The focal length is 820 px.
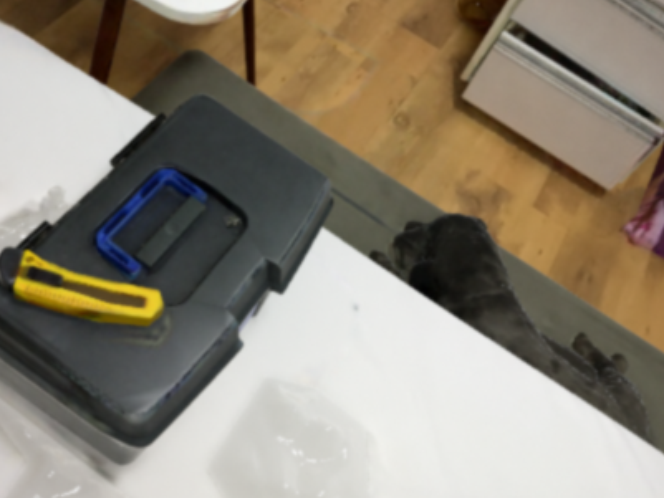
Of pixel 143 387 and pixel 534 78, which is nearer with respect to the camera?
pixel 143 387

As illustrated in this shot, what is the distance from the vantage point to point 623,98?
2010 millimetres

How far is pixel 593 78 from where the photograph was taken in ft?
6.62

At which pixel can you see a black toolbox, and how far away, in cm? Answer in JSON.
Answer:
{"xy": [153, 364], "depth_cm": 71.5}

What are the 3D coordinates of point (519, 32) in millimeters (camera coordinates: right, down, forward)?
(458, -532, 2042)

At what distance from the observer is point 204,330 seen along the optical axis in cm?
74.7

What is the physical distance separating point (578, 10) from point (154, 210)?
4.343ft

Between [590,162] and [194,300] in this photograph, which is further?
[590,162]

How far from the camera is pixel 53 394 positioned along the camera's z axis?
708 mm

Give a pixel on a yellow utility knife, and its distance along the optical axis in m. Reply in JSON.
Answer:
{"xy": [91, 298], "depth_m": 0.707}

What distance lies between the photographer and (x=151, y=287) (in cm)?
76.7

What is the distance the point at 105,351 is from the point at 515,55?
1.46 meters

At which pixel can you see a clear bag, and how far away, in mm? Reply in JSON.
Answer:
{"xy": [272, 472], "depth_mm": 801}

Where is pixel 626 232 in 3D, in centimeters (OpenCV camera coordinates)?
(73.5, -4.1, 208.8)

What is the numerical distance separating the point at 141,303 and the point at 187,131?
0.710ft

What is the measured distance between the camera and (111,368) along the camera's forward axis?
0.70 metres

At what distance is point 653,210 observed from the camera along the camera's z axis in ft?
6.84

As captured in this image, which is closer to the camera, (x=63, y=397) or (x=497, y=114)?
(x=63, y=397)

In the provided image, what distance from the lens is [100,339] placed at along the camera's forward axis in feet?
2.34

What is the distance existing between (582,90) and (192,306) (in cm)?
140.6
